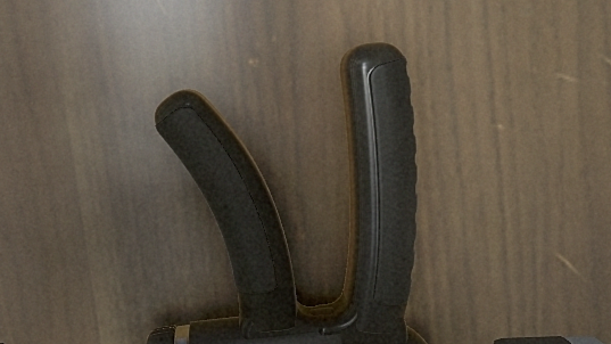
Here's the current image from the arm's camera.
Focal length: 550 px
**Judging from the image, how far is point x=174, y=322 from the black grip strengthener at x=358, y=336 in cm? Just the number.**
7

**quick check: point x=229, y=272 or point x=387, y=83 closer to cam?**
point x=387, y=83

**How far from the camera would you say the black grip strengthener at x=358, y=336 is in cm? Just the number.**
19

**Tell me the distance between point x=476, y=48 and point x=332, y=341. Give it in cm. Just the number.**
11

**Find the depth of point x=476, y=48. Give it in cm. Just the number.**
20

